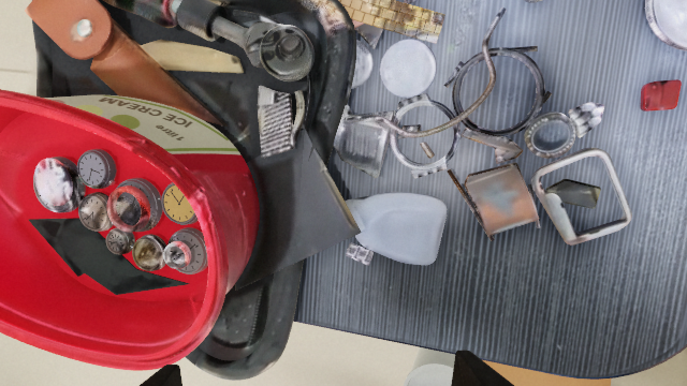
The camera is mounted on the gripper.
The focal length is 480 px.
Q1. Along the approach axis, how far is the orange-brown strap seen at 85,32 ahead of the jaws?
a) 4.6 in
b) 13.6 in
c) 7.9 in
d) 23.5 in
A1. c

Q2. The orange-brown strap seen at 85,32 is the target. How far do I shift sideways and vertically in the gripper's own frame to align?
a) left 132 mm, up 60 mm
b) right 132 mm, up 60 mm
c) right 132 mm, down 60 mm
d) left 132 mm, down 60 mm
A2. a

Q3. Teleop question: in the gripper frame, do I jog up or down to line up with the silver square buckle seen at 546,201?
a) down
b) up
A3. a

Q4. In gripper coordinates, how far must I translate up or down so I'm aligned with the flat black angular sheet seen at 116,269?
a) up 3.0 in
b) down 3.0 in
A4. b

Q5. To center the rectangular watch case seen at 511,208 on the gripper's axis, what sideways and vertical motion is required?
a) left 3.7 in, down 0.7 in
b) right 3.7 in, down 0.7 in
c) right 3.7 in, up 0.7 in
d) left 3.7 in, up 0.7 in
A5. b

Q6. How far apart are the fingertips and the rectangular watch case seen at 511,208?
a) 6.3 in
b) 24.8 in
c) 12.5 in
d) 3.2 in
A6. a

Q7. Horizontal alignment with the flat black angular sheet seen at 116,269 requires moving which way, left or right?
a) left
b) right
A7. a

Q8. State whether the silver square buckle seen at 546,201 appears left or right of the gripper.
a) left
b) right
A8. b

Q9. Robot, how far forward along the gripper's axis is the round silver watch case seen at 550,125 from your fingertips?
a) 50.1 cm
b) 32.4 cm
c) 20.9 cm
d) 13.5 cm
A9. d

